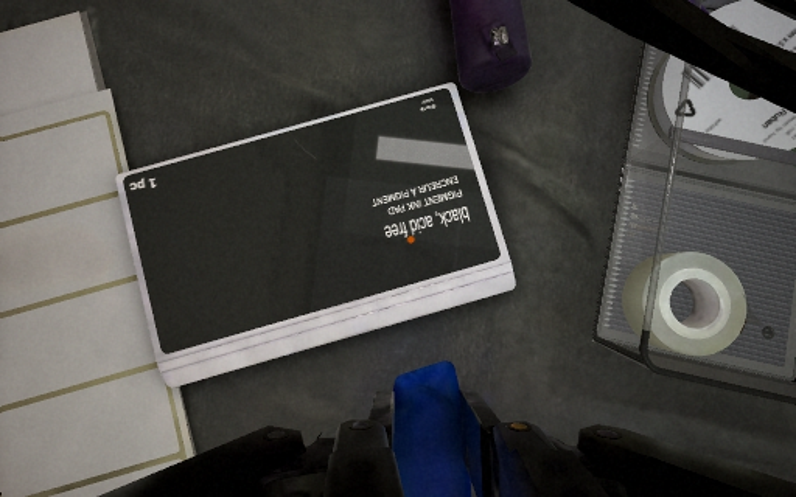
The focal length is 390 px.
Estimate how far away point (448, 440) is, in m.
0.129
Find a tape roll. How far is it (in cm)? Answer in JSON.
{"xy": [715, 308], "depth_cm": 20.2}
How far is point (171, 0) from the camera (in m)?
0.238
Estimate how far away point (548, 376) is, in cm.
21.9
